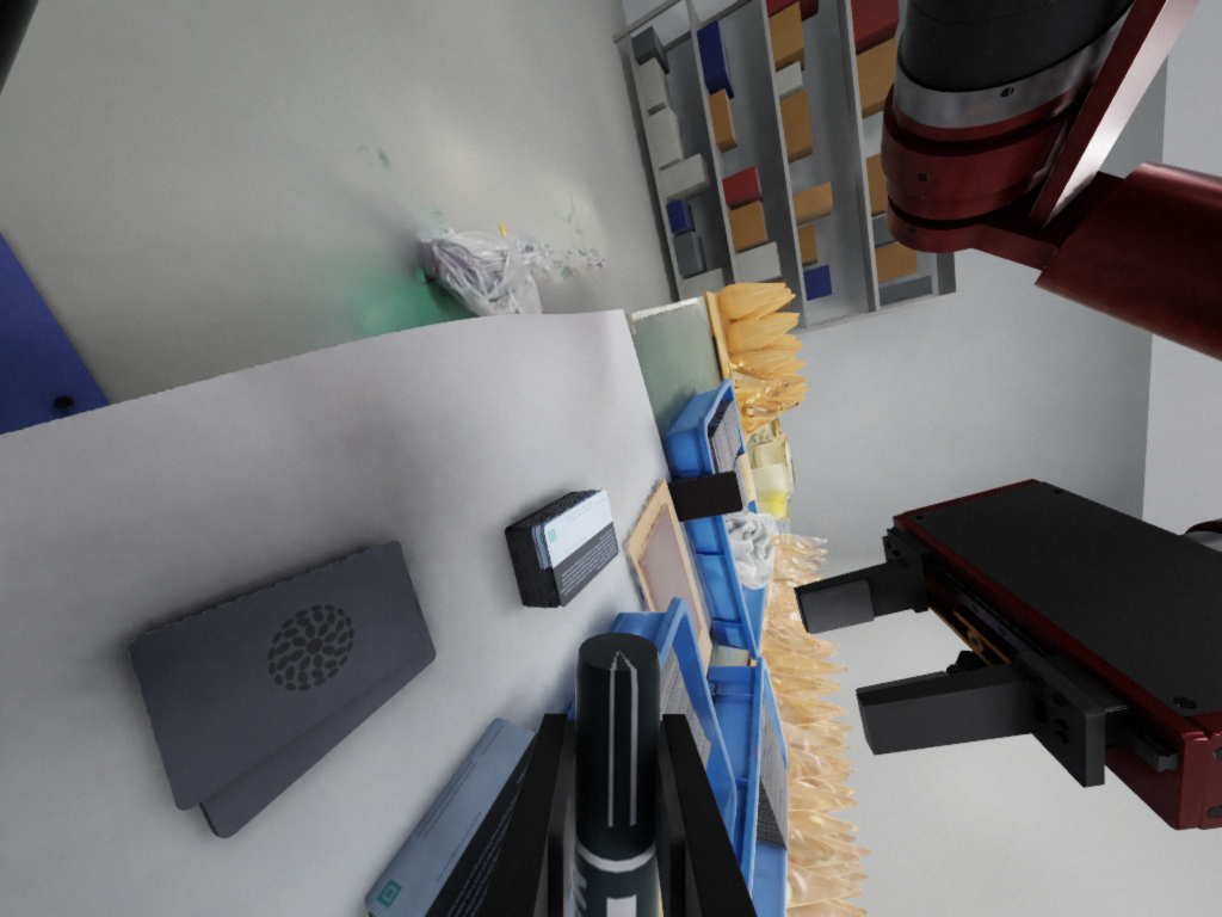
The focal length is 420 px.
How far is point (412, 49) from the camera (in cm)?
125.8
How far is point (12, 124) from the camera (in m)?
0.59
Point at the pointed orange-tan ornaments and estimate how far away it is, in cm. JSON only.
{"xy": [757, 336], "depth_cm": 94.0}
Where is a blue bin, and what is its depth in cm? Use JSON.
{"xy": [748, 605], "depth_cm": 70.1}
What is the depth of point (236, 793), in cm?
13.4
